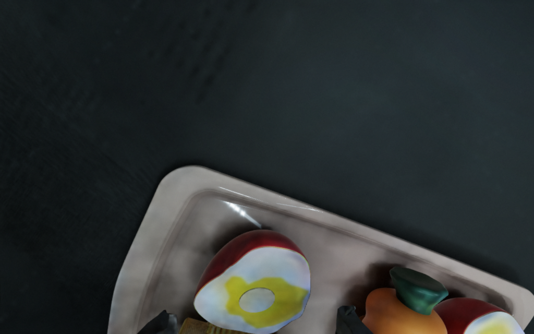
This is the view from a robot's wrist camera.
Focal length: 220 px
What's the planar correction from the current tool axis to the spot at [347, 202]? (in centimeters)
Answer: Go 4.6cm to the right and 3.5cm up.
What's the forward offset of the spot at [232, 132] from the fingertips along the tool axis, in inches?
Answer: Close to 1.3in.
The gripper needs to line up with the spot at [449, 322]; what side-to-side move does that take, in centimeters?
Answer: I'd say 9.6cm to the right.
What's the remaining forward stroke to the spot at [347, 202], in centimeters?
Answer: I'd say 3.4cm.
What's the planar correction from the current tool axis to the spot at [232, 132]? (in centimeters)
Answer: Shift 1.3cm to the left and 7.2cm up.
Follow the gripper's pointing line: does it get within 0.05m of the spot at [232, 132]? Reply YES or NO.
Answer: NO
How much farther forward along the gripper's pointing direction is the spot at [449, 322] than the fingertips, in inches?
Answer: The spot at [449, 322] is 0.6in ahead.
